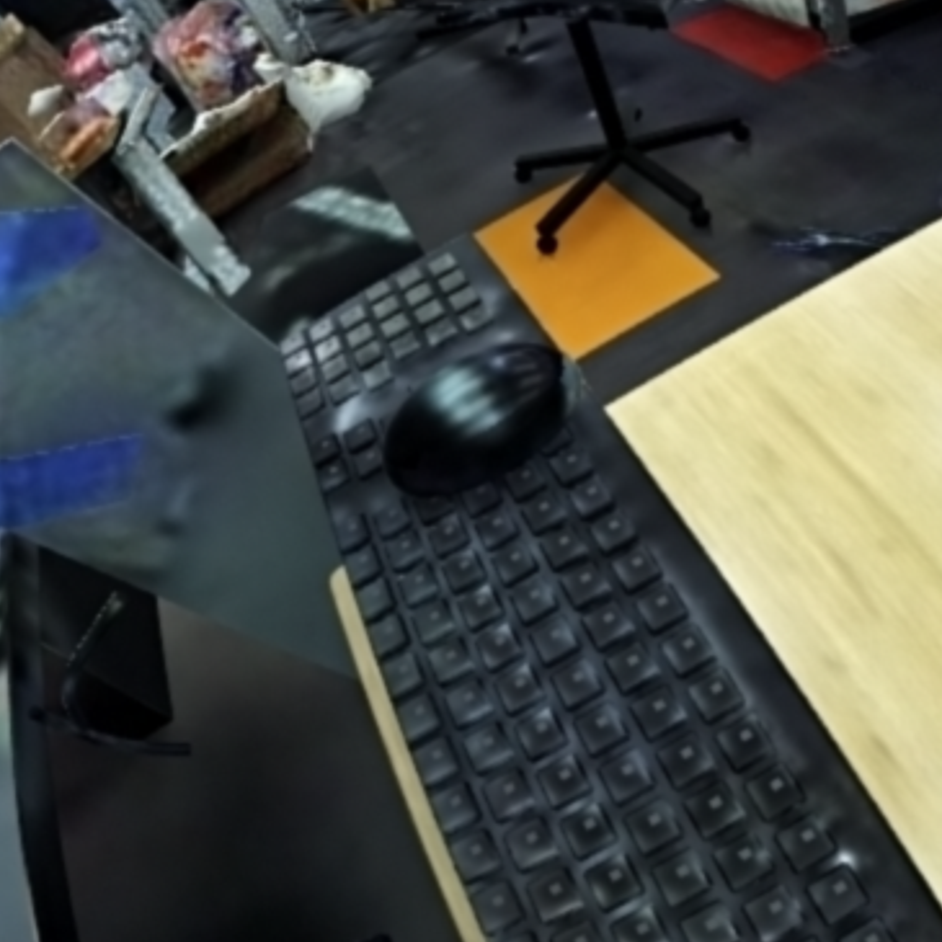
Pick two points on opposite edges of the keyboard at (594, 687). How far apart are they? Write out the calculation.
True size ≈ 12.9 cm
Opposite edges: (420, 786), (743, 604)
Size in pixels = √((743 - 420)² + (786 - 604)²) = 371 px
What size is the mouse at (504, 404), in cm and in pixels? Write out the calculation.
True size ≈ 9.1 cm
Opposite edges: (382, 466), (577, 368)
Size in pixels = √((577 - 382)² + (466 - 368)²) = 218 px
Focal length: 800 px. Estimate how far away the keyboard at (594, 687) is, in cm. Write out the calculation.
Depth = focal length · true size / size in pixels = 800 · 12.9 / 371 = 27.8 cm
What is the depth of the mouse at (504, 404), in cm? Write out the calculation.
Depth = focal length · true size / size in pixels = 800 · 9.1 / 218 = 33.4 cm
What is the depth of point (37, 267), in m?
0.375
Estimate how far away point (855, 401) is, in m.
0.379
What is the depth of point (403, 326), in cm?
40.0
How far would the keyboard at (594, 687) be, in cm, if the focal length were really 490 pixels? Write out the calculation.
Depth = focal length · true size / size in pixels = 490 · 12.9 / 371 = 17.0 cm
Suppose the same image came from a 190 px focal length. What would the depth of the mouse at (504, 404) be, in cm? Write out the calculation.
Depth = focal length · true size / size in pixels = 190 · 9.1 / 218 = 7.9 cm
